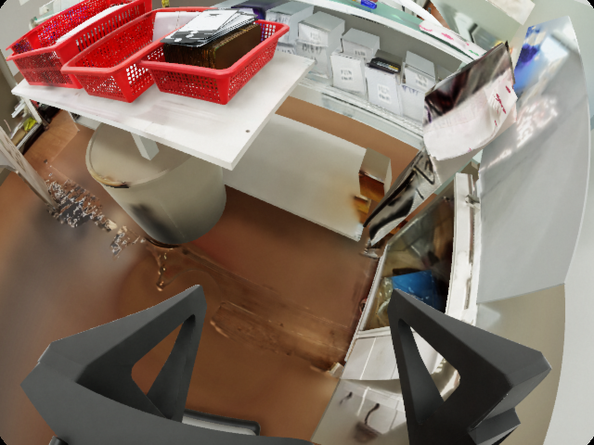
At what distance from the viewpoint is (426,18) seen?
42.2 centimetres

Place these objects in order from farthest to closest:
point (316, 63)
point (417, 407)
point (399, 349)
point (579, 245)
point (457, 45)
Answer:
point (579, 245) → point (316, 63) → point (457, 45) → point (399, 349) → point (417, 407)

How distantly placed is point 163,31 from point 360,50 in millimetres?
458

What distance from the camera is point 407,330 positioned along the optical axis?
0.319 feet

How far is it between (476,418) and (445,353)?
24 mm

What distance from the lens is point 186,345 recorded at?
9.2cm

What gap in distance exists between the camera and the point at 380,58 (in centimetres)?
46.5

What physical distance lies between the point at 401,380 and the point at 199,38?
0.429m

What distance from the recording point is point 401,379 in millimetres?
88

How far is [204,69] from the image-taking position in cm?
27.1

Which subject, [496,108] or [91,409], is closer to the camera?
[91,409]

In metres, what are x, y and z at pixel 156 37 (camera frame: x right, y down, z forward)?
(-0.335, -0.441, 0.421)

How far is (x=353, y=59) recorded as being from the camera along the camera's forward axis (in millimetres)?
460

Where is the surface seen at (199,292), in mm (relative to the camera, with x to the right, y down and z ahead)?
(-45, 32, 106)

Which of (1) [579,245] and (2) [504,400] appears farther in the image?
(1) [579,245]

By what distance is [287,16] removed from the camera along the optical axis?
0.407 metres

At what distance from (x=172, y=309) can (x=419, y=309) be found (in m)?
0.091
